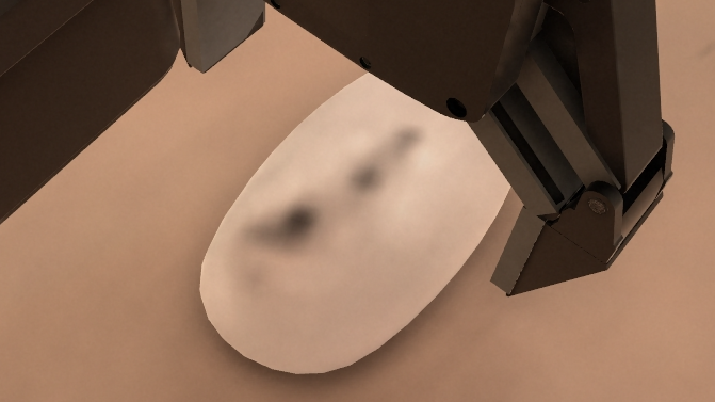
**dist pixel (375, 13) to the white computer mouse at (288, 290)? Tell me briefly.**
Around 88 millimeters, point to point.

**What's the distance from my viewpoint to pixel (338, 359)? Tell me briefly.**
About 250 millimeters from the camera.

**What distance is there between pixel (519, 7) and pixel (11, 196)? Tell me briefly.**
Approximately 90 millimeters.

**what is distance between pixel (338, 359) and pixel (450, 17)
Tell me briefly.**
They're about 113 millimeters apart.

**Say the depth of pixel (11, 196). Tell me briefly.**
Approximately 102 millimeters.

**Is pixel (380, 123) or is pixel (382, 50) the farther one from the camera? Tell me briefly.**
pixel (380, 123)

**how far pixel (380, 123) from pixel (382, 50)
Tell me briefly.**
Around 83 millimeters.

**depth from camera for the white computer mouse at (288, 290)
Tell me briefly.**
Estimated at 242 millimeters.

